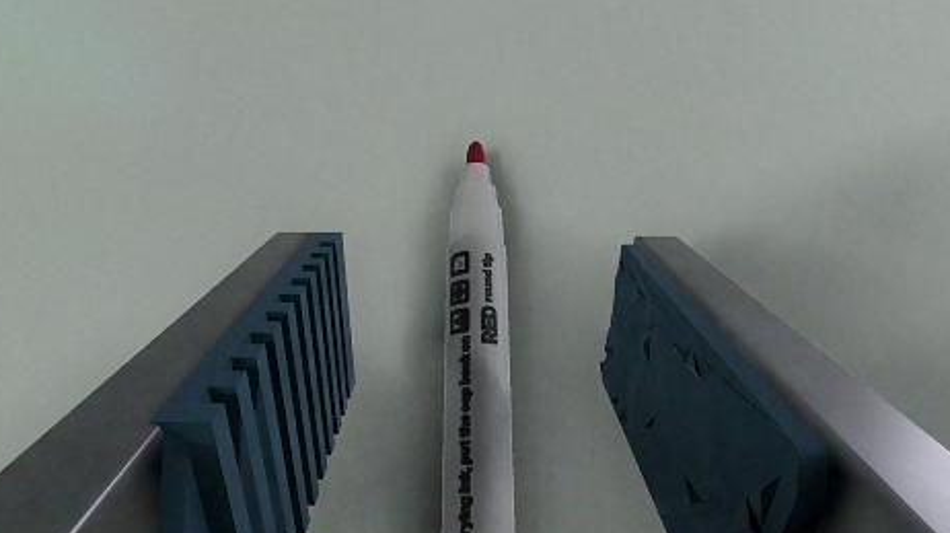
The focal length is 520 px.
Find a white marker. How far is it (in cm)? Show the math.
Position in the image: (484, 404)
Endpoints: (442, 464), (511, 464)
Apparent size = 511 - 442 = 69 px
Physical size ≈ 1.2 cm
Distance = focal length · physical size / apparent size = 520 · 1.2 / 69 = 9.0 cm
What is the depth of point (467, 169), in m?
0.113
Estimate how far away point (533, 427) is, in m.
0.103
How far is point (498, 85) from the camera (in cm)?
13.1
